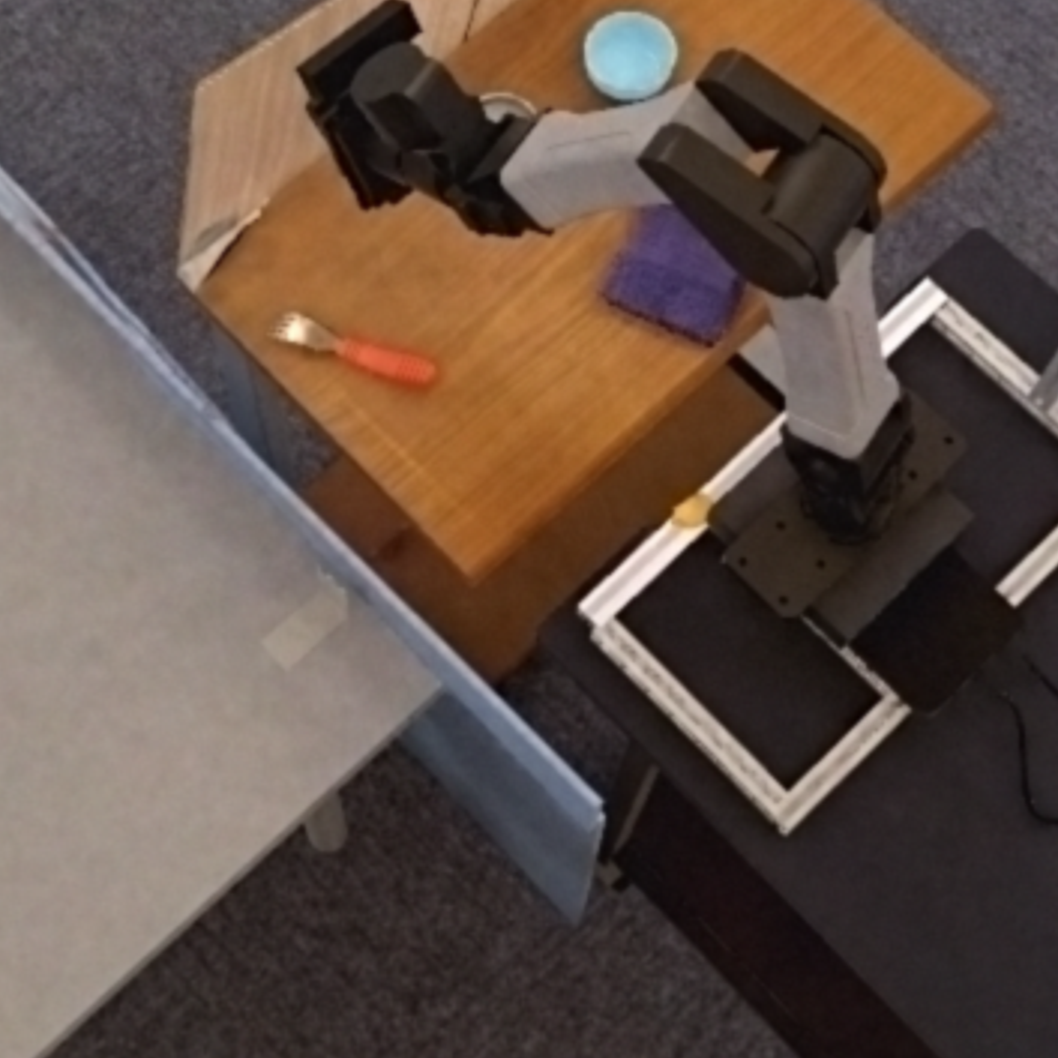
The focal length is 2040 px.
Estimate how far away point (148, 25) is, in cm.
256.3
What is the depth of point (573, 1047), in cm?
209.5
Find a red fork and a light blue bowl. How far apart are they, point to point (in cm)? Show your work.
Red fork: at (319, 340), depth ≈ 161.2 cm
Light blue bowl: at (639, 64), depth ≈ 171.0 cm
Gap across the image ≈ 35.2 cm
Depth gap = 171.0 - 161.2 = 9.8 cm
Straight-line distance = √(gap across the image² + depth gap²) = √(35.2² + 9.8²) = 36.5 cm
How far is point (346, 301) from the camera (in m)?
1.634
